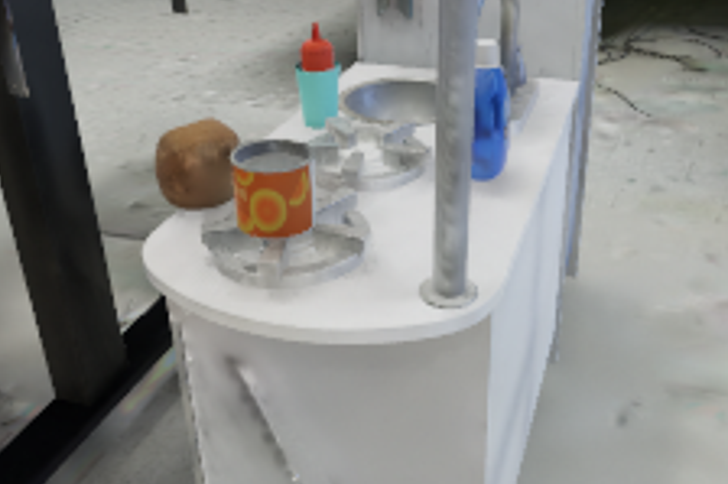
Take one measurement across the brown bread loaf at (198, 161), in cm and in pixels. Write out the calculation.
Real size ~ 8.0 cm
Opposite edges: (198, 121), (198, 211)
Size in pixels = 211 - 121 = 90 px
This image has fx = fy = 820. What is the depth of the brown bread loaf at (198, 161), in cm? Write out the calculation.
Distance from the camera = focal length * real size / size in pixels = 820 * 8.0 / 90 = 72.9 cm
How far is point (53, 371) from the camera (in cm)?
102.9
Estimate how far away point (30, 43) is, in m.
0.862
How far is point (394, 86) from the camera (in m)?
1.047
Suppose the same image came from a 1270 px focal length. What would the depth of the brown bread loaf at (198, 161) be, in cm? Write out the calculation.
Distance from the camera = focal length * real size / size in pixels = 1270 * 8.0 / 90 = 112.9 cm
